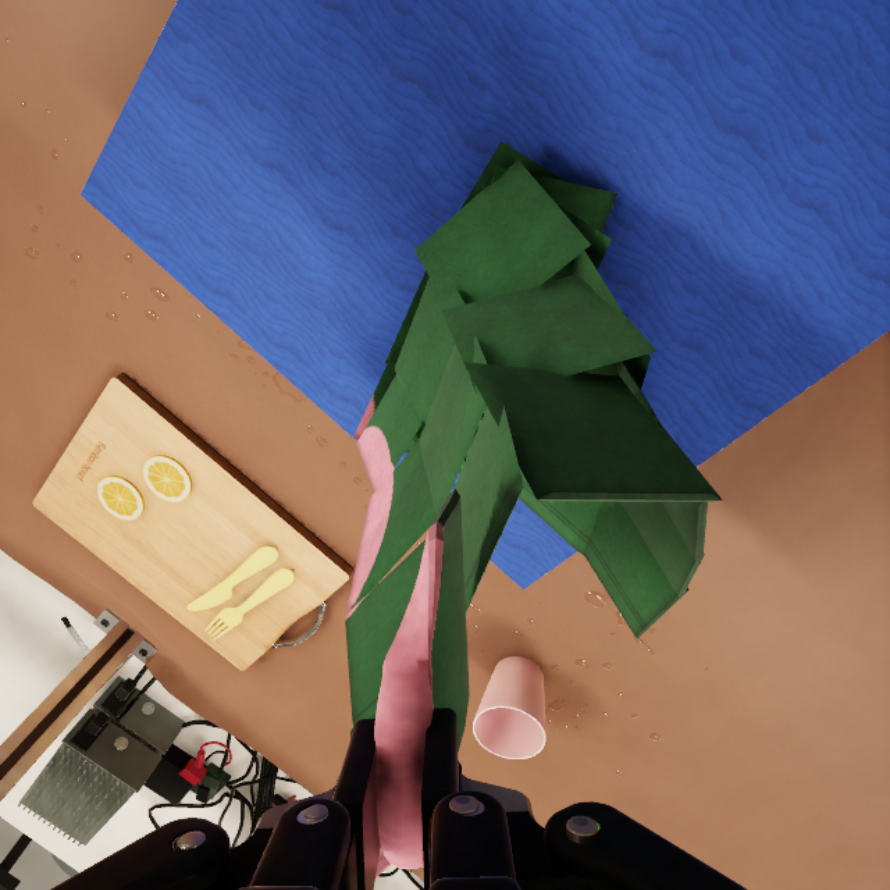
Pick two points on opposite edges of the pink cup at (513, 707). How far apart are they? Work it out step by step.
Real size ≈ 7.1 cm
Edges: (478, 707), (544, 707)
Size in pixels = 544 − 478 = 66 px
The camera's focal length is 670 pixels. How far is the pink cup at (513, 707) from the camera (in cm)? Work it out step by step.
Depth = focal length × real size ÷ size in pixels = 670 × 7.1 ÷ 66 = 72.1 cm
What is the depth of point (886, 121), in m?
0.383
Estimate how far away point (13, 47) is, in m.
0.586
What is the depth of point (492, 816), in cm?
10.5
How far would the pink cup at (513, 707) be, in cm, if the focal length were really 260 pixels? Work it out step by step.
Depth = focal length × real size ÷ size in pixels = 260 × 7.1 ÷ 66 = 28.0 cm
